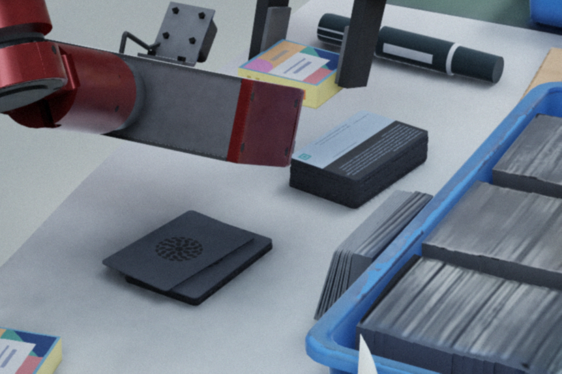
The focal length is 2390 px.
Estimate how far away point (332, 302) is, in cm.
140.1
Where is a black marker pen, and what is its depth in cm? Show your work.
Pixel: (480, 62)
Opposite edges: (436, 71), (443, 39)
Apparent size = sqrt((443 - 436)^2 + (71 - 39)^2) = 33 px
Actual size: about 2.3 cm
Depth = focal length * actual size / apparent size = 2390 * 2.3 / 33 = 166.6 cm
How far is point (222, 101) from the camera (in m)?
1.227
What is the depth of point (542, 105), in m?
1.542
